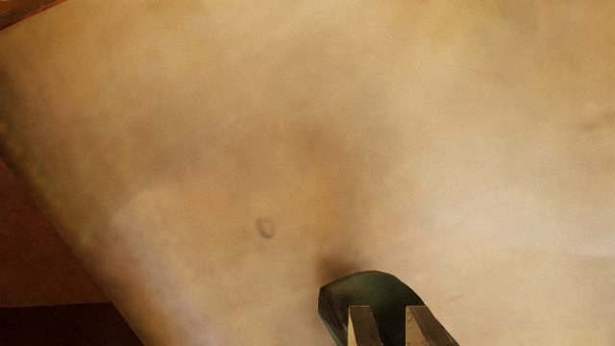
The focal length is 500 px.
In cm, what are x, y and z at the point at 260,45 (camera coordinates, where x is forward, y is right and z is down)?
(26.3, -2.5, -6.7)

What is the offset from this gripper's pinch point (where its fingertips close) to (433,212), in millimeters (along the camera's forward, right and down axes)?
(140, 51, -30)

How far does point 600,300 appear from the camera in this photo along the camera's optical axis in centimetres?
32.7

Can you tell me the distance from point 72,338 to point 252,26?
741 millimetres

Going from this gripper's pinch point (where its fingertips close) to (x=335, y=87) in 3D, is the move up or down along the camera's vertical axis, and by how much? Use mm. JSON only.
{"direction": "up", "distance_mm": 101}

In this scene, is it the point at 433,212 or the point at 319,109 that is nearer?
the point at 319,109

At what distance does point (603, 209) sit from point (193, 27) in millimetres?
263

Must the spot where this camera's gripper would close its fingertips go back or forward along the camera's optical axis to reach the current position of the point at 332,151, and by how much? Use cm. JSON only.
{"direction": "forward", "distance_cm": 12.3}

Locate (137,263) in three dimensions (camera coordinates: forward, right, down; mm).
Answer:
(322, -109, 59)

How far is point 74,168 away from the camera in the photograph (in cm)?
29.5

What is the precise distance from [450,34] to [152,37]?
0.156 metres

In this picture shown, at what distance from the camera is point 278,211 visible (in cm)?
30.3

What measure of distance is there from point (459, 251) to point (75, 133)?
0.241 meters

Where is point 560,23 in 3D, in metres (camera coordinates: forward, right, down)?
(0.265, 0.134, -0.079)

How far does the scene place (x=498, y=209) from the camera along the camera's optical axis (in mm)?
305

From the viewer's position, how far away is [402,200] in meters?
0.302

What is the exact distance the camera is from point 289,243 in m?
0.311

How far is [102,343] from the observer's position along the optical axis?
0.793m

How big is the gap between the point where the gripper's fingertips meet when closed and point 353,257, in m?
0.150

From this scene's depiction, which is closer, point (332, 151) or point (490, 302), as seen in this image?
point (332, 151)

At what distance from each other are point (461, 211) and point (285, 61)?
5.52 inches

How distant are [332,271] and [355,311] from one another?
163 mm

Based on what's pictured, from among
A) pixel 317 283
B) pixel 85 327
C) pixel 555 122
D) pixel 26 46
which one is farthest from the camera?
pixel 85 327

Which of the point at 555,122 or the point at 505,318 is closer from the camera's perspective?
the point at 555,122

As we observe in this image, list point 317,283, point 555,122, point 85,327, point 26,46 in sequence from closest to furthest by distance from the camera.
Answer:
1. point 26,46
2. point 555,122
3. point 317,283
4. point 85,327

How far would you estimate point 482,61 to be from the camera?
0.891ft

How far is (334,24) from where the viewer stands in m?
0.260
